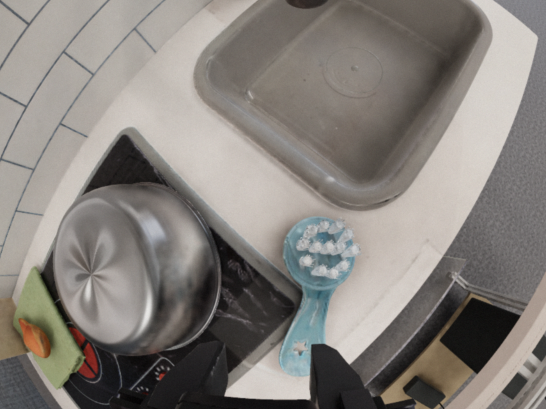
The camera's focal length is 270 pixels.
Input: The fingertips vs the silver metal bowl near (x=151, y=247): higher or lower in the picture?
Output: lower
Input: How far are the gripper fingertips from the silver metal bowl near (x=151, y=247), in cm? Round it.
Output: 8
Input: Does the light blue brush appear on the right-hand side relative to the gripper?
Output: yes
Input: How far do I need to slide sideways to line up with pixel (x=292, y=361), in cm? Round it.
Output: right: 1
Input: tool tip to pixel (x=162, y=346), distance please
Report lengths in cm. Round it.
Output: 6
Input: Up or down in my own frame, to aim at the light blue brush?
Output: up
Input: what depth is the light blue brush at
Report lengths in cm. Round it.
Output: 12
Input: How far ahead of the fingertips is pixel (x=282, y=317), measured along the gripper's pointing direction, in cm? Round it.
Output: 5
